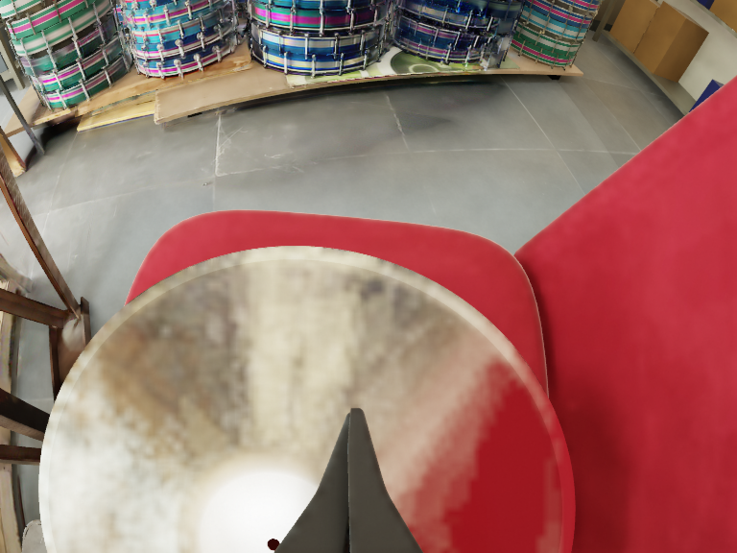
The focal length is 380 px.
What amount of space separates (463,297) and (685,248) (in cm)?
20.5

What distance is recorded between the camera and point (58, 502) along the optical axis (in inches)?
5.45

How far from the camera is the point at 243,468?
12.4 centimetres

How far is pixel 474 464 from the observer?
0.159m

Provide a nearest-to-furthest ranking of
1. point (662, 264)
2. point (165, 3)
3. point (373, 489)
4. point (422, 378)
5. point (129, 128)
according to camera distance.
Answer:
1. point (373, 489)
2. point (422, 378)
3. point (662, 264)
4. point (165, 3)
5. point (129, 128)

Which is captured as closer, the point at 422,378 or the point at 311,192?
the point at 422,378

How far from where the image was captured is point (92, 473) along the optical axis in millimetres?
137

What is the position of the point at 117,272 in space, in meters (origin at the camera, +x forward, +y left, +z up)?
(0.788, 0.616, 0.011)

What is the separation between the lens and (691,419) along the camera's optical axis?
18.2 cm

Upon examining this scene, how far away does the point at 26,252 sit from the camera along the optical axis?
0.775 m

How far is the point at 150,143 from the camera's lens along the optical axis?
100.2 cm

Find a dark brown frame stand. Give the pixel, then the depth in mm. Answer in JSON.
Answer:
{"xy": [64, 346], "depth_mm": 675}

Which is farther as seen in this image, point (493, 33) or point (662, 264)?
point (493, 33)

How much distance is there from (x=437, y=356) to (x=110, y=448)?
0.578 feet

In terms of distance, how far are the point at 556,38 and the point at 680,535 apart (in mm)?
1703

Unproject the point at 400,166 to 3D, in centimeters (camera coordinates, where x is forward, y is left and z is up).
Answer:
(103.8, -9.1, 31.1)

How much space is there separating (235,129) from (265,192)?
0.296 meters

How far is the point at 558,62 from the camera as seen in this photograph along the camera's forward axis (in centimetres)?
132.9

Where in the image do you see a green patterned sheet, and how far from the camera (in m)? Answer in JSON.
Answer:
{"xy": [412, 63], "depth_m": 1.181}
